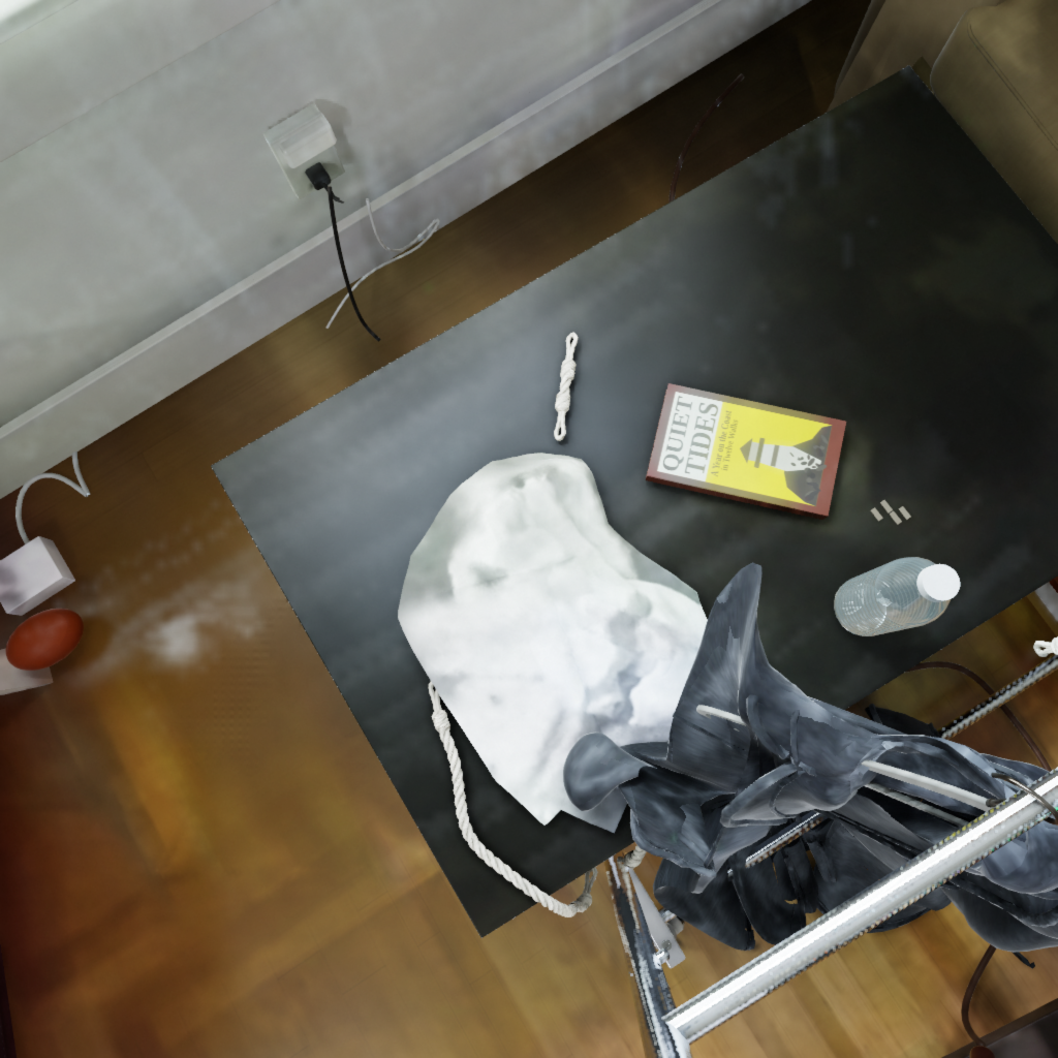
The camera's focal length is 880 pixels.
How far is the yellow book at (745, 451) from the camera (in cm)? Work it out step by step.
Actual size ≈ 19.0 cm
Edges: (656, 432), (836, 471)
Size in pixels = sqrt((836 - 656)^2 + (471 - 432)^2) = 184 px
Depth = focal length * actual size / size in pixels = 880 * 19.0 / 184 = 90.9 cm
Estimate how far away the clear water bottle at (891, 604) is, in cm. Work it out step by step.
Actual size ≈ 5.9 cm
Edges: (876, 568), (902, 630)
Size in pixels = sqrt((902 - 876)^2 + (630 - 568)^2) = 67 px
Depth = focal length * actual size / size in pixels = 880 * 5.9 / 67 = 77.5 cm
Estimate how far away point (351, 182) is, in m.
1.29
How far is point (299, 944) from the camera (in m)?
1.29
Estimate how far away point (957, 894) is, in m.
1.03
